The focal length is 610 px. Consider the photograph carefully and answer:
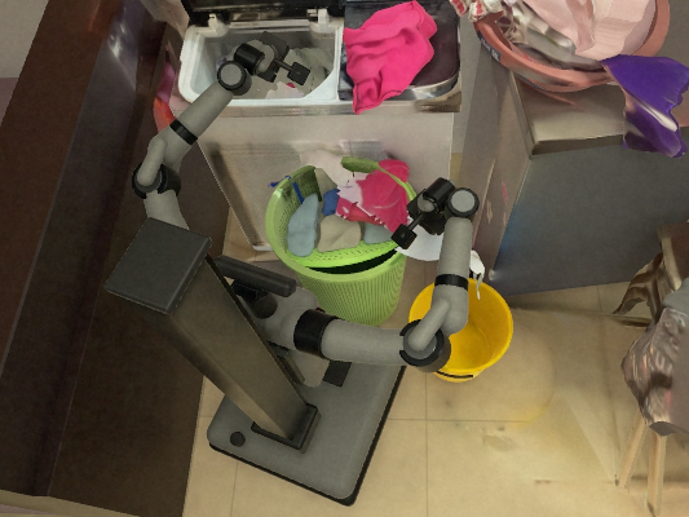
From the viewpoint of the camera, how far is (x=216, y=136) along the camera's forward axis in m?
1.714

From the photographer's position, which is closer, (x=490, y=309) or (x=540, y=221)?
(x=540, y=221)

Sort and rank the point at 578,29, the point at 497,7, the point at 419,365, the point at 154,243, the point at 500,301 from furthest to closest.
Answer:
the point at 500,301 → the point at 497,7 → the point at 578,29 → the point at 419,365 → the point at 154,243

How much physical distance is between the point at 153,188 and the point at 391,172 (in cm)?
67.4

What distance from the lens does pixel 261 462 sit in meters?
1.774

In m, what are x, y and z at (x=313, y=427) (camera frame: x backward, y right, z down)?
(-1.741, -0.088, 0.480)

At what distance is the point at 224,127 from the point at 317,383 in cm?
73.6

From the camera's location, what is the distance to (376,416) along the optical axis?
1.795 metres

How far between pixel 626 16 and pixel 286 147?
93.8 cm

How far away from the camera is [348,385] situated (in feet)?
6.011

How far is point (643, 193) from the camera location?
1.590m

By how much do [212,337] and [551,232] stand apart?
110.3 cm

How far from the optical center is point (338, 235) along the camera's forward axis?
5.789 ft

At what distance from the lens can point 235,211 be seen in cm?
206.6

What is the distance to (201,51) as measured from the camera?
1.699 m

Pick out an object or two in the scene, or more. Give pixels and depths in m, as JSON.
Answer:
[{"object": "tall green plastic laundry basket", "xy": [369, 294], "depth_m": 1.771}, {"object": "grey-blue garment", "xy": [301, 219], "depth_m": 1.798}, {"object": "brown cloth", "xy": [675, 400], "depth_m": 1.398}, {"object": "hot pink garment", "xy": [369, 61], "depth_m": 1.473}]

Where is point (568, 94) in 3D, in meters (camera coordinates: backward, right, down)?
(-1.417, 0.527, -0.385)

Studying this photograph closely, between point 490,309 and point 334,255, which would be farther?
point 490,309
